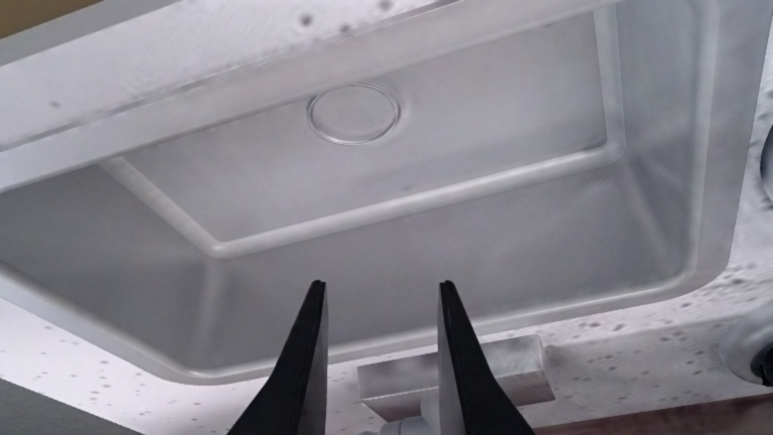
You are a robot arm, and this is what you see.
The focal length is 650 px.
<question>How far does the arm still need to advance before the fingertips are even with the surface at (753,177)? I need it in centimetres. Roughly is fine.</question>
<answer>Approximately 8 cm</answer>
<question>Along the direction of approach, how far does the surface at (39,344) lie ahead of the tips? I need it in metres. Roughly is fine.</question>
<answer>Approximately 0.10 m</answer>
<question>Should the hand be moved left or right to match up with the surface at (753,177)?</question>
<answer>Right</answer>
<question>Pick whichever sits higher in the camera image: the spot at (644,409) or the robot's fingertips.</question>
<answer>The robot's fingertips</answer>
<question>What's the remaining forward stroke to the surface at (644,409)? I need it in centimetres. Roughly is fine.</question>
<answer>Approximately 18 cm</answer>
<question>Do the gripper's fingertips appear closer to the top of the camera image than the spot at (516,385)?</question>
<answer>Yes</answer>
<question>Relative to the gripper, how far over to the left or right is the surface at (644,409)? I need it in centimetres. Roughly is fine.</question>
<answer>Right by 17 cm</answer>
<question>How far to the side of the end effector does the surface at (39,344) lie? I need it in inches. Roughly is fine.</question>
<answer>Left by 6 in</answer>
